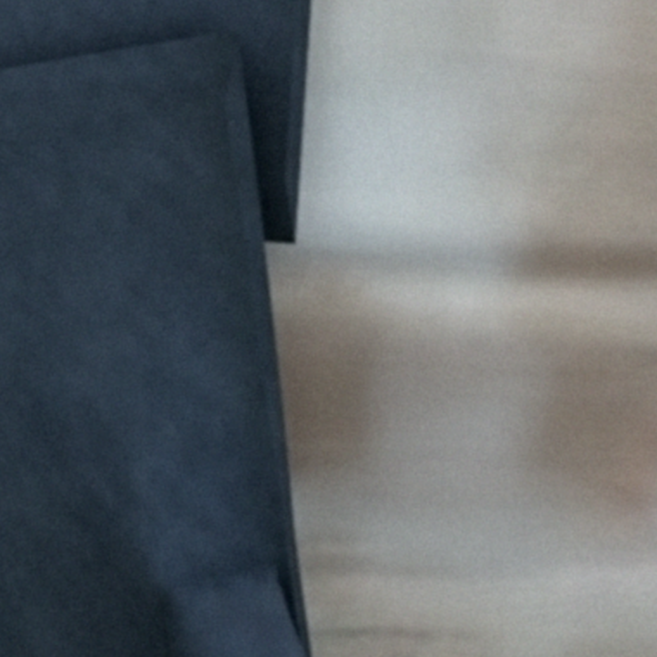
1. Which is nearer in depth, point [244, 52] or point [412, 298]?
point [244, 52]
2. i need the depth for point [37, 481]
9.9 centimetres
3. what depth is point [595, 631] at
16.1 centimetres
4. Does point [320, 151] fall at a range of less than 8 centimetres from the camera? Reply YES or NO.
NO
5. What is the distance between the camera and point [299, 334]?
14.1 centimetres
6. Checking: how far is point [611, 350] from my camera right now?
15.4 centimetres
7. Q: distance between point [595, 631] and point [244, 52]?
10.7 centimetres
